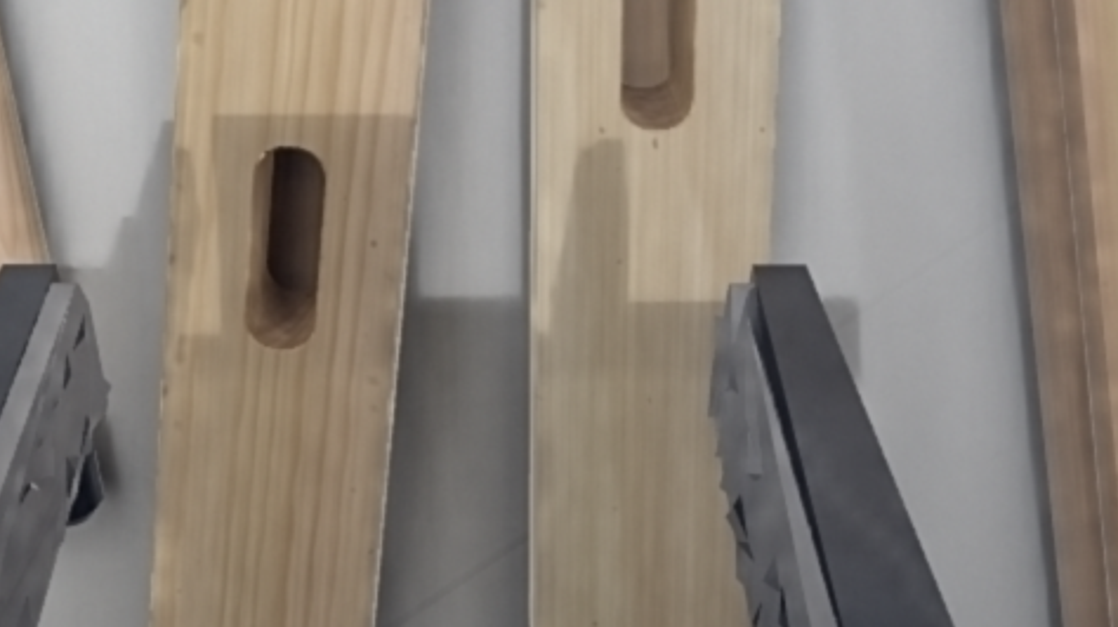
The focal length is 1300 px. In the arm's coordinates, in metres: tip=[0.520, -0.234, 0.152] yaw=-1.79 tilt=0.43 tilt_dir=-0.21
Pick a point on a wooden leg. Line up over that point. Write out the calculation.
Wooden leg: at (293, 142)
Where the gripper would land: (441, 118)
Error right in the picture: about -0.020 m
Error up in the picture: about 0.001 m
Picture right, in the arm's axes = (cos(yaw), sin(yaw)) = (cos(-1.79), sin(-1.79)) = (-0.217, -0.976)
Picture up, in the arm's axes = (-sin(yaw), cos(yaw)) = (0.976, -0.217)
Move = error right * picture right + error up * picture up = -0.020 * (-0.217, -0.976) + 0.001 * (0.976, -0.217) = (0.005, 0.019) m
Target = tip + move = (0.520, -0.234) + (0.005, 0.019) = (0.525, -0.215) m
Length of the move = sqrt(0.005^2 + 0.019^2) = 0.01965 m
Lined up to begin with (within 0.02 m)? 0.01965 < 0.02, so yes
